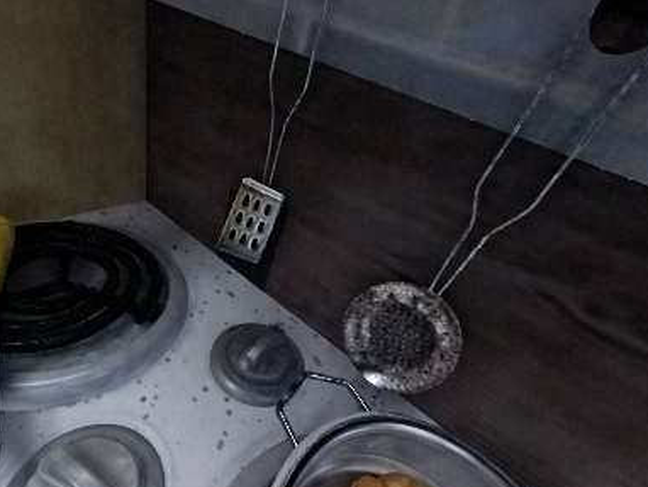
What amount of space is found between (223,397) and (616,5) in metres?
0.181

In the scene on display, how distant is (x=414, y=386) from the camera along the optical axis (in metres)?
0.150

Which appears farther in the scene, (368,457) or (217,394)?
(217,394)

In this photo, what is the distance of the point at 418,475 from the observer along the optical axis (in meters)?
0.120

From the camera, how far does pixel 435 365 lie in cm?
15.0

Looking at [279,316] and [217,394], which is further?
[279,316]

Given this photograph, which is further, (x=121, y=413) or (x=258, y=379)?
(x=258, y=379)

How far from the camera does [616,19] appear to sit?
0.105 metres

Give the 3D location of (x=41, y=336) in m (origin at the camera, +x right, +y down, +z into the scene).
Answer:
(-0.122, 0.042, 0.112)

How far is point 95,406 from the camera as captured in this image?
112 millimetres

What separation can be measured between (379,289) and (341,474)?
0.270 ft

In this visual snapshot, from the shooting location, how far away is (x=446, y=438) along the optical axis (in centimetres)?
11.3

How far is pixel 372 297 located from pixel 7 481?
16.5 cm

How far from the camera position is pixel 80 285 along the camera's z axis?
0.142 metres

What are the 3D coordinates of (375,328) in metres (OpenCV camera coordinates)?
(0.023, 0.047, 0.161)

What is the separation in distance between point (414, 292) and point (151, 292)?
0.133m

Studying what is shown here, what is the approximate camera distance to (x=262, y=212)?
180 mm
